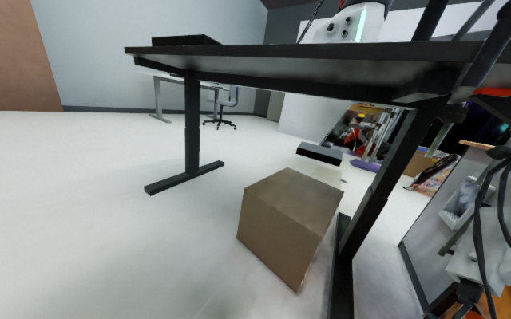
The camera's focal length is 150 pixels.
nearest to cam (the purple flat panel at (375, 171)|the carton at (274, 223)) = the carton
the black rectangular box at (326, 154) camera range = 192 centimetres
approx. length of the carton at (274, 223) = 43 centimetres
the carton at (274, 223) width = 30 centimetres
